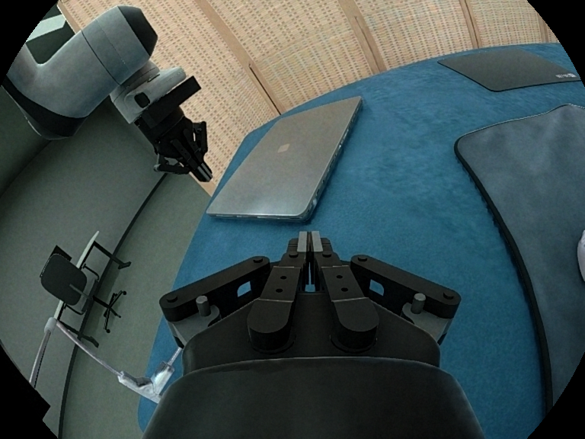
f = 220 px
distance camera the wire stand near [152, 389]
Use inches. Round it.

Its depth is about 6 in.

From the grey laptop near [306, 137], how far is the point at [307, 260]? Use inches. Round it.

About 11 in, straight-line.

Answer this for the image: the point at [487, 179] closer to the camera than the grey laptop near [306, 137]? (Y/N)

Y

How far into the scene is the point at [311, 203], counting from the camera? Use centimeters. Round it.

About 24 cm.

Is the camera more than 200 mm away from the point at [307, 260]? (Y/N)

N

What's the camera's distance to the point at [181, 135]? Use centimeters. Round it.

It's 32 cm away.

